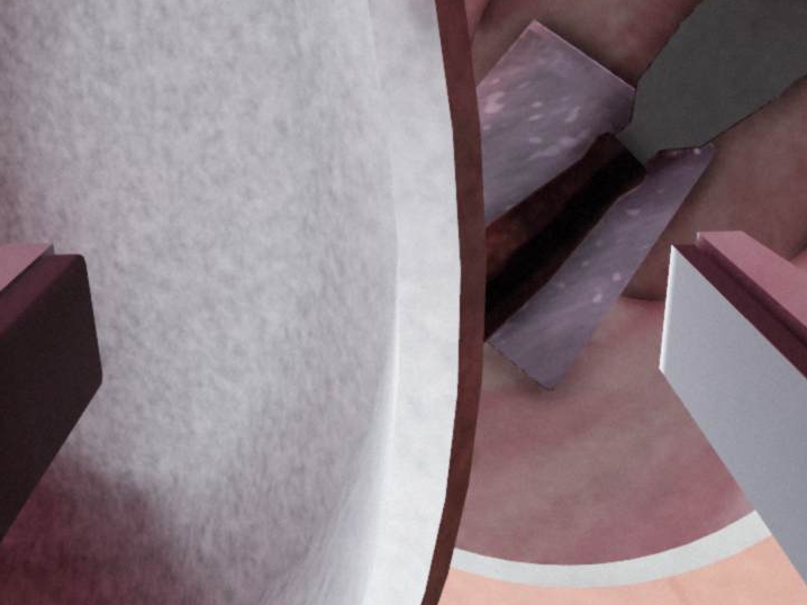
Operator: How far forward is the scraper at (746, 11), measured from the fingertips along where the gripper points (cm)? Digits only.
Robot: 28
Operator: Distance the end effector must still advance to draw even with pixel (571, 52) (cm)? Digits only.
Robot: 31
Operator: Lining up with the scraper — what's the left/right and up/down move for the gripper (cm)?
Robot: 14 right, then 1 up
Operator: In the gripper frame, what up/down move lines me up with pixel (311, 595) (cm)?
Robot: 7 down
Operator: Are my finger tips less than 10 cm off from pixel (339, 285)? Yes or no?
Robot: Yes
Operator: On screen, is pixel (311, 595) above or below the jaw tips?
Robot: Below
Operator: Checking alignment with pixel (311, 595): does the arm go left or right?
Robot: left
